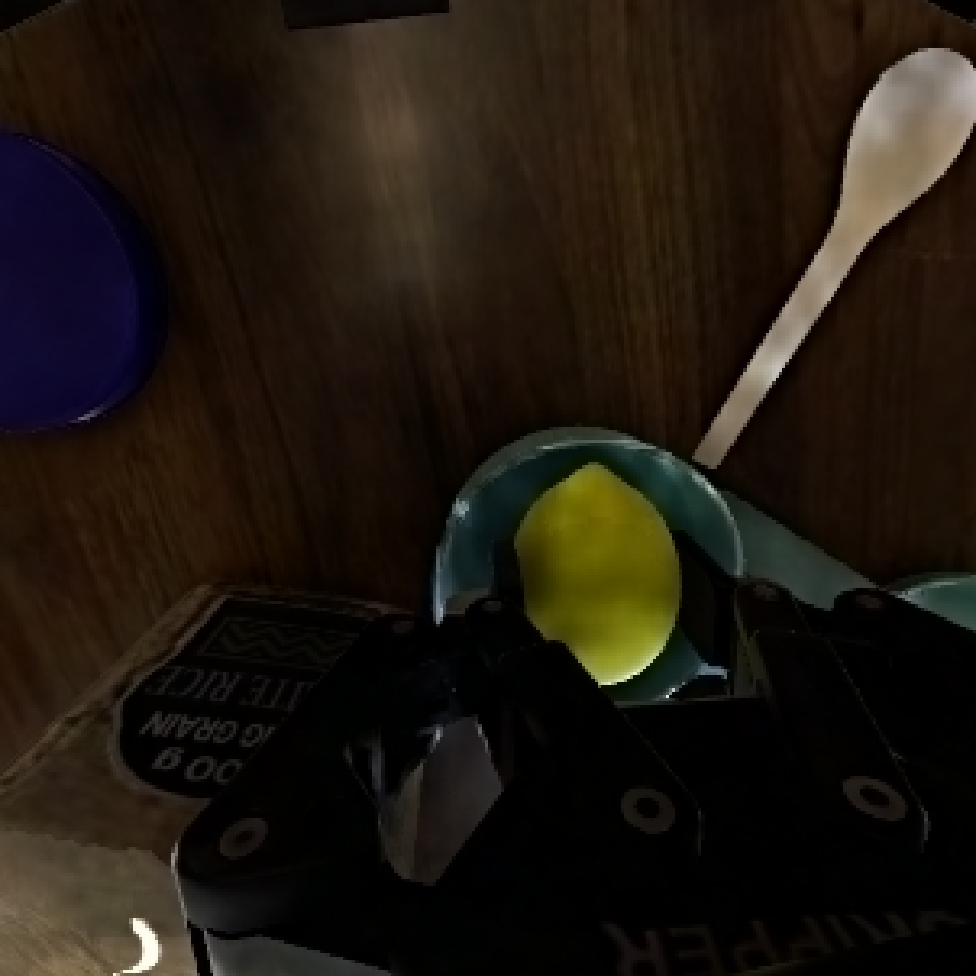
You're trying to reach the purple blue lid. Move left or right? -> left
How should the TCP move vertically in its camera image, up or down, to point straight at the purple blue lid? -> up
